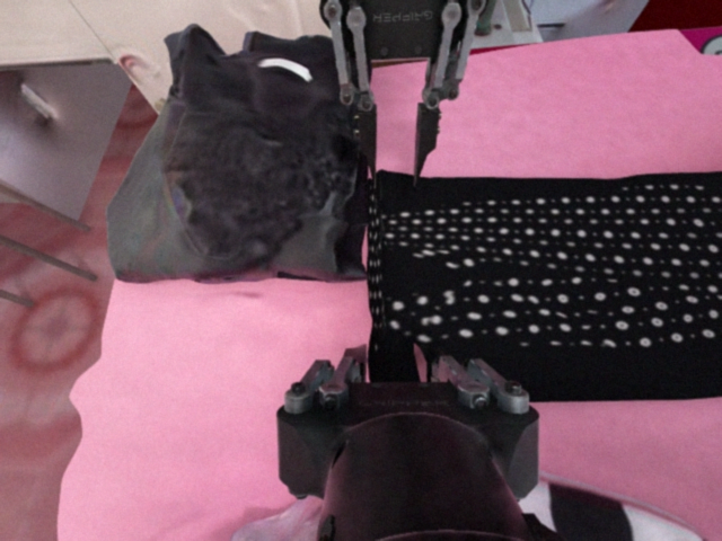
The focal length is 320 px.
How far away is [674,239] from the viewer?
29.1 cm

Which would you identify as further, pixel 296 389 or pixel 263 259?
pixel 263 259

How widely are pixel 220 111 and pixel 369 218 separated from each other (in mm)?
187

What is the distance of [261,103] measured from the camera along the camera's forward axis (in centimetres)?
32.0

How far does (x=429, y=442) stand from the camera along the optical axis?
7.4 cm

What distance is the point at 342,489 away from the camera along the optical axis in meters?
0.070

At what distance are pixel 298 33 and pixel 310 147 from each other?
29.4 centimetres

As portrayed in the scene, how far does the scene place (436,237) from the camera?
0.303 m

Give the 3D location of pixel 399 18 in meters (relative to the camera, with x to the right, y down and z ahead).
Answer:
(0.022, -0.143, 0.179)

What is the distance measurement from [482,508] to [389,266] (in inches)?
9.51

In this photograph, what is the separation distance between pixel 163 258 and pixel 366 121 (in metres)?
0.200

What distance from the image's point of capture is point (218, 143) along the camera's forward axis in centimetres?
29.6

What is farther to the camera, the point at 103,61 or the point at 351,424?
the point at 103,61

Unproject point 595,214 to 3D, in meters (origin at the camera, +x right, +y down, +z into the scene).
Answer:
(0.225, -0.054, 0.304)

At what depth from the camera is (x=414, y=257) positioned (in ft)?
0.972

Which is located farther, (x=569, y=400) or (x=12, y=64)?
(x=12, y=64)

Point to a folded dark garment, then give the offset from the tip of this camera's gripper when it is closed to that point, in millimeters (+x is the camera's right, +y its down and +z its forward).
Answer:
[302, 244], offset (-71, -78, 42)

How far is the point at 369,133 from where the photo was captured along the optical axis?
225 mm
